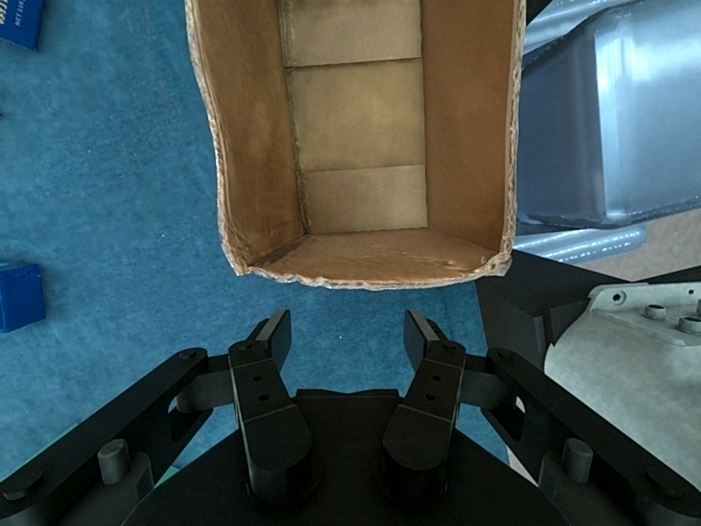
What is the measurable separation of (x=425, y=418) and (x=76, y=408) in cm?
48.3

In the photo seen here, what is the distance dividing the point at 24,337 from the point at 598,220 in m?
0.656

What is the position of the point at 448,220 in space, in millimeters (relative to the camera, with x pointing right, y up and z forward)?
(80, 34, 226)

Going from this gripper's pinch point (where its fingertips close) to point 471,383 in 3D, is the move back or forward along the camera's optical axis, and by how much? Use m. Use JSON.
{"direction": "back", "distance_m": 0.050}

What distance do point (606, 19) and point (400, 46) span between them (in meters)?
0.177

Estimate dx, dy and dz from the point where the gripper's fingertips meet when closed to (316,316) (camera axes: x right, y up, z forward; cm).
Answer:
(-3.8, -2.7, 17.1)

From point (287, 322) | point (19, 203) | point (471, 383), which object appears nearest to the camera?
point (471, 383)

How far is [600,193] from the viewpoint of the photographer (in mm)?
277

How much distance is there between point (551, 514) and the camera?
51 millimetres

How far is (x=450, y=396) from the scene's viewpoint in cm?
7.2

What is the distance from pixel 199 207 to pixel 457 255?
264 mm

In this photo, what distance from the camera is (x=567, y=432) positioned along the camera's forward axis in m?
0.069

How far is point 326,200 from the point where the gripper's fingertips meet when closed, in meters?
0.171

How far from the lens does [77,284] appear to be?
0.314 metres

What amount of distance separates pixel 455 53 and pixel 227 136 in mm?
161

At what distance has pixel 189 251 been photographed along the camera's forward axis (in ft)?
1.003

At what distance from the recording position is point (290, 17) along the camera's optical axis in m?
0.253

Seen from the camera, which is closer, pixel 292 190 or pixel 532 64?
pixel 292 190

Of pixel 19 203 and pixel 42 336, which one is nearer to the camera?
pixel 19 203

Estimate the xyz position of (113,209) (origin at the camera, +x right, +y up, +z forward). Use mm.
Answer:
(-253, 57, 296)

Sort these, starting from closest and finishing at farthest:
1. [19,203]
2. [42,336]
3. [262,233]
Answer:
[262,233] < [19,203] < [42,336]

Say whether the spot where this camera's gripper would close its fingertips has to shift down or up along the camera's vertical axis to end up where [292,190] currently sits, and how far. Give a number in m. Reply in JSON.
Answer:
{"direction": "up", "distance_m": 0.103}

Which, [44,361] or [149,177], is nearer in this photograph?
[149,177]

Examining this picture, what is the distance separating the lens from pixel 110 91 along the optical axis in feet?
0.894

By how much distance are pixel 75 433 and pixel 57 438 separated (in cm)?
41.6

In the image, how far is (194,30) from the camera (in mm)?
123

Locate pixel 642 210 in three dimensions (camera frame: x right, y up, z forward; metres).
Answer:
(0.283, 0.051, 0.269)
